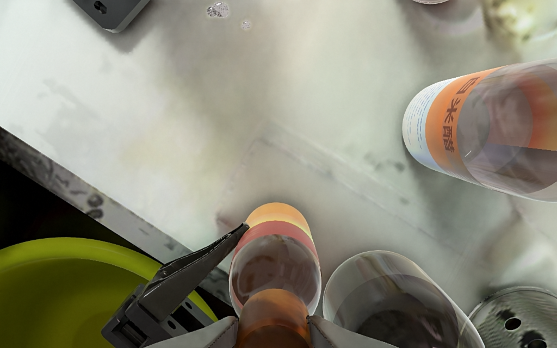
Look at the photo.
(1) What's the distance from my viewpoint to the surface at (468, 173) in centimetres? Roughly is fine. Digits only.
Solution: 22
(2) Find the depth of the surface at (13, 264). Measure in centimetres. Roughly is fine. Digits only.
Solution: 40
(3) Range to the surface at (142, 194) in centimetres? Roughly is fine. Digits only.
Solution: 32
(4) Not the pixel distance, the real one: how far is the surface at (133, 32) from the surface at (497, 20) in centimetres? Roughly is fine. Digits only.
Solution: 28
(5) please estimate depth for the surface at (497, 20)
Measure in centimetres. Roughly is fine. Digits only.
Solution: 30
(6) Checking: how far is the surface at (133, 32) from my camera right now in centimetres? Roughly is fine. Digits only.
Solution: 30
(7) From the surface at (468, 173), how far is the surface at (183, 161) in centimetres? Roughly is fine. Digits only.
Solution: 20
